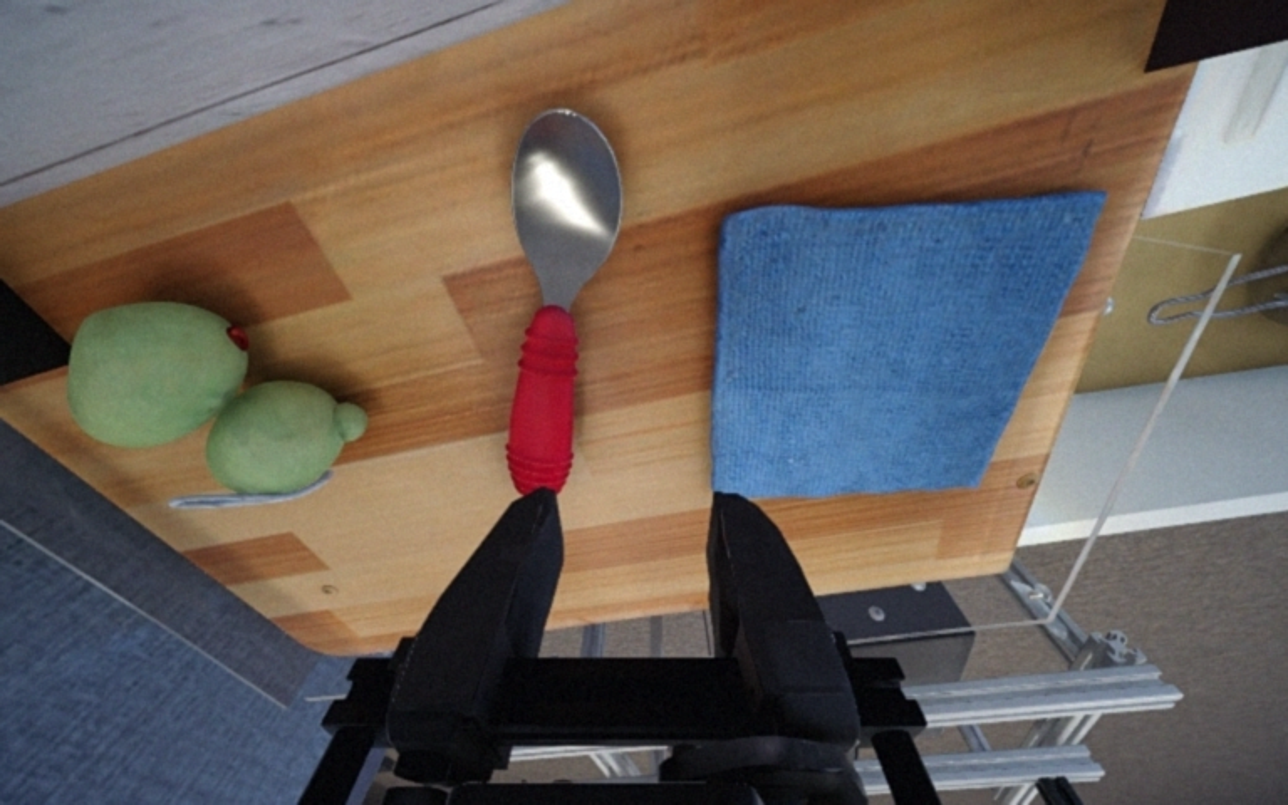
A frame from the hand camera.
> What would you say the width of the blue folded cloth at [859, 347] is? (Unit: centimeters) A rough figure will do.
~10 centimeters
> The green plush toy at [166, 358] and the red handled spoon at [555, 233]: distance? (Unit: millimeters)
~113 millimeters
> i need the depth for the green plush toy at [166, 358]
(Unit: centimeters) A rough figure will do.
~11 centimeters
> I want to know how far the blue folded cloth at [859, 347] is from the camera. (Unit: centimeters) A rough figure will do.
~13 centimeters
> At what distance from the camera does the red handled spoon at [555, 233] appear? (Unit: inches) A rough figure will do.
~5 inches
